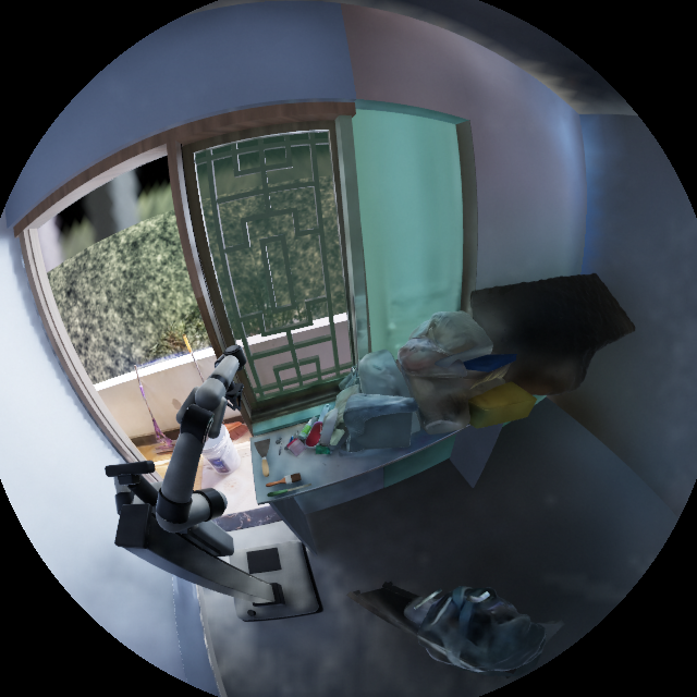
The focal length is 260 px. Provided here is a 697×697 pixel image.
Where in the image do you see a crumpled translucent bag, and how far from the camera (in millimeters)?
(454, 614), 477 millimeters

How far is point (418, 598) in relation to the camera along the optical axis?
65.9 cm

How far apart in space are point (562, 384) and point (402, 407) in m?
0.866

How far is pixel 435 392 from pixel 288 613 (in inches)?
53.87

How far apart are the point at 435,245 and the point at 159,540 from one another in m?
1.429

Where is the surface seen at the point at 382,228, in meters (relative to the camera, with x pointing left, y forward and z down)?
(-0.135, 0.928, -0.474)

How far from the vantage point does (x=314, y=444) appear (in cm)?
96.5

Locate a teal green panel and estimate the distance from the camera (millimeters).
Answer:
(386, 192), 861 millimeters

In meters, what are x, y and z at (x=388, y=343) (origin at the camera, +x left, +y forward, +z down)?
(-0.186, 1.191, -0.023)

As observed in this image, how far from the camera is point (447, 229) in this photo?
1.016 metres

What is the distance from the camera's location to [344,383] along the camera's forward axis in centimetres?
118.8

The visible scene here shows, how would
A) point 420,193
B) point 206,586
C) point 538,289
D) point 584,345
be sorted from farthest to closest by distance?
1. point 538,289
2. point 584,345
3. point 420,193
4. point 206,586

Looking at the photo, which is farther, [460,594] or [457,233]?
[457,233]

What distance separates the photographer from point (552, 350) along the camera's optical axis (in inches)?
39.69

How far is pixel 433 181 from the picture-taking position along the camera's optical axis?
0.891 m

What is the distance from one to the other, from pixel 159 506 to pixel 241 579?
0.597 m

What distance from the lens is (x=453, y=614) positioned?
480mm

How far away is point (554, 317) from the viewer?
1.090 m

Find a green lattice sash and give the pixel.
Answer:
(293,190)

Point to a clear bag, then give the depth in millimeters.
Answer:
[464, 332], 1009 millimeters

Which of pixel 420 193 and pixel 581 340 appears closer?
pixel 420 193
